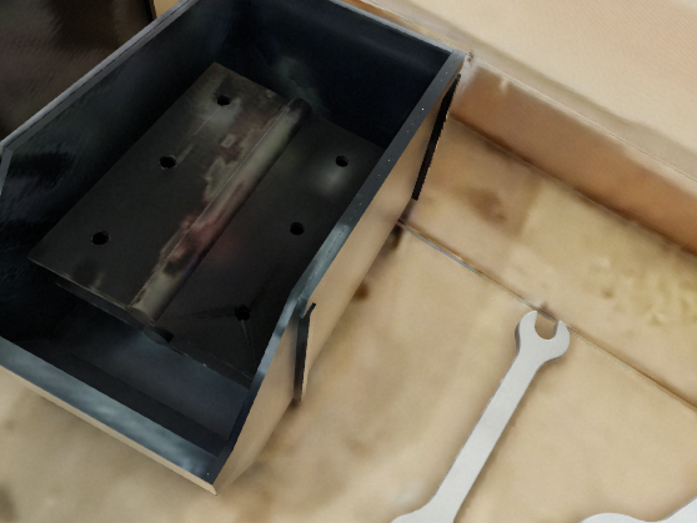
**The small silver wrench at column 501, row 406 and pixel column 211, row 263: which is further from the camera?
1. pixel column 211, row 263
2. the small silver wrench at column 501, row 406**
2

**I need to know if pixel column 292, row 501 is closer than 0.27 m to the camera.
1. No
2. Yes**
2

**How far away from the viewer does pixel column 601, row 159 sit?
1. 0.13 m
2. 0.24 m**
2

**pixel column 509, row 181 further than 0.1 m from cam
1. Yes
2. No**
1

